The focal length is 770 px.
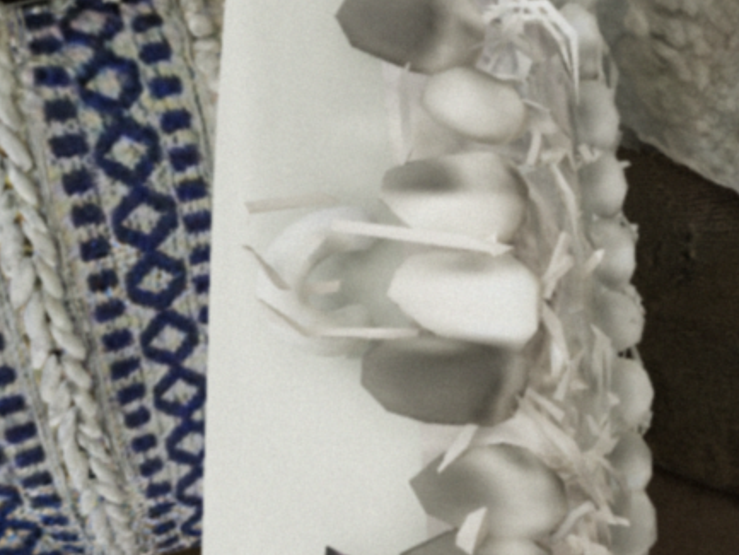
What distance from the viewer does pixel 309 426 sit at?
0.526 feet

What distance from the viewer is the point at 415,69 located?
0.15m

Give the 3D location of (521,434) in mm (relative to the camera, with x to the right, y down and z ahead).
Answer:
(29, 30, 148)

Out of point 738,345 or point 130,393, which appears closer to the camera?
point 130,393

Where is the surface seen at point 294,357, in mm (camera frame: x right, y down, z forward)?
(-16, 17, 165)

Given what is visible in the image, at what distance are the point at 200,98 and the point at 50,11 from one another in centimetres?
10.9

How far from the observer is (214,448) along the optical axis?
0.21m

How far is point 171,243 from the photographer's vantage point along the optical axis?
0.51 metres

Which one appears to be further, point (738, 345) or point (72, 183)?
point (738, 345)

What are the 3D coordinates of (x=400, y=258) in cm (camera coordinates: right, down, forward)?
(0.6, -0.4, 15.0)

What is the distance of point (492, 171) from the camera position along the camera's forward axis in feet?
0.47

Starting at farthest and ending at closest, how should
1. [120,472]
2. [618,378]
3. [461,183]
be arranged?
1. [120,472]
2. [618,378]
3. [461,183]

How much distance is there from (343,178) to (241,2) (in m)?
0.07

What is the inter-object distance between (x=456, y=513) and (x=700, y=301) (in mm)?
495

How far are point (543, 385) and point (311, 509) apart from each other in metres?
0.05

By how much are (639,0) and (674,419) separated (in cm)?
35.3

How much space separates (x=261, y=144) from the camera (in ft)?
0.58

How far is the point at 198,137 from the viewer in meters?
0.50

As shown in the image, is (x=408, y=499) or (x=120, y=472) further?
(x=120, y=472)

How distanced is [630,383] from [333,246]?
81mm

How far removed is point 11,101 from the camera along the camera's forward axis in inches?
18.36

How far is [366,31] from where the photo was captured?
0.15 metres

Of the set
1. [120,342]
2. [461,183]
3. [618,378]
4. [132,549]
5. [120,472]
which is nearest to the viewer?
[461,183]
